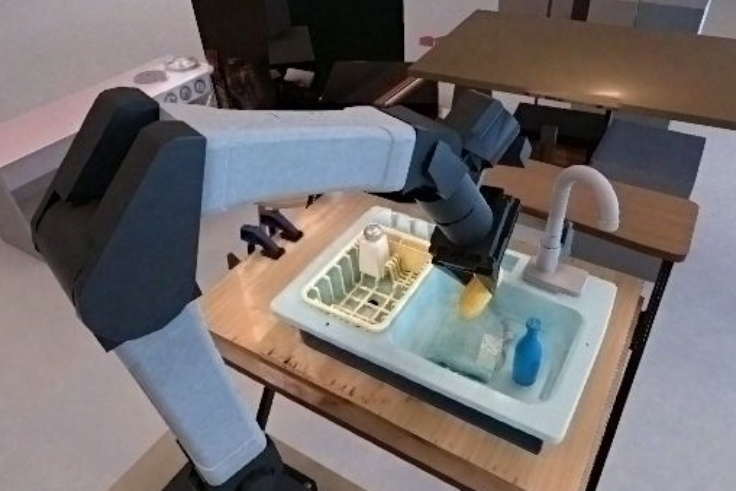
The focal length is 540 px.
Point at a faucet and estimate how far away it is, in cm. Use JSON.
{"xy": [570, 286], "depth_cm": 70.7}
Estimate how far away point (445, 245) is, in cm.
60.0
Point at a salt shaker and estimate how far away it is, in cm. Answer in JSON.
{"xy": [373, 264], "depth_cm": 77.2}
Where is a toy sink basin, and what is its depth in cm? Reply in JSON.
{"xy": [407, 342], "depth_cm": 71.4}
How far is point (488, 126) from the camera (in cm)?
51.4
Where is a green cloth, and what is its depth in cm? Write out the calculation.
Position in the image: (473, 343)
Edge pixels: (443, 323), (501, 351)
Span in pixels = sqrt((501 - 443)^2 + (351 - 323)^2) = 64 px
Physical span ≈ 8.7 cm
Depth = focal length * physical span / span in pixels = 540 * 8.7 / 64 = 73.4 cm
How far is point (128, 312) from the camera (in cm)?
30.0
